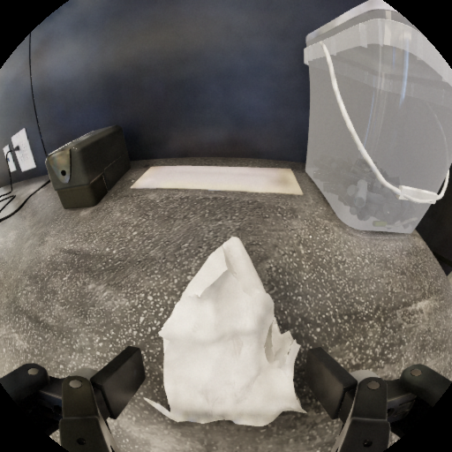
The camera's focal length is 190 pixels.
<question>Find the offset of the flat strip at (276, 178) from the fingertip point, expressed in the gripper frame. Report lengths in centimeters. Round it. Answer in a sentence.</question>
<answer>In gripper coordinates, the offset from the fingertips to the flat strip at (276, 178) is 8 centimetres right, 18 centimetres up and 18 centimetres forward.</answer>
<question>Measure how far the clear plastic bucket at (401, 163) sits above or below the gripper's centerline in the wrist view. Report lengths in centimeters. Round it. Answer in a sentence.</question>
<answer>Seen from the wrist camera, the clear plastic bucket at (401, 163) sits off the gripper axis vertically, at 14 centimetres up.</answer>
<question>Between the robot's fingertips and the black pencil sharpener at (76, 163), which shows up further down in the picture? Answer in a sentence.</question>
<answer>The robot's fingertips are further down in the picture.</answer>
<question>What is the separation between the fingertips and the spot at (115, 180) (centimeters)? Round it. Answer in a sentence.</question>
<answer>The spot at (115, 180) lies roughly 33 centimetres from the fingertips.</answer>
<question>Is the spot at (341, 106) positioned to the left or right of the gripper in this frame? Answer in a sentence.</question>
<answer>In the photo, the spot at (341, 106) is found to the right of the gripper.</answer>
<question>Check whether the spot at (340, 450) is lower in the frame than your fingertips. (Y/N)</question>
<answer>Y.</answer>
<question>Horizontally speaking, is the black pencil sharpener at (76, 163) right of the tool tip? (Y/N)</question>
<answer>N</answer>
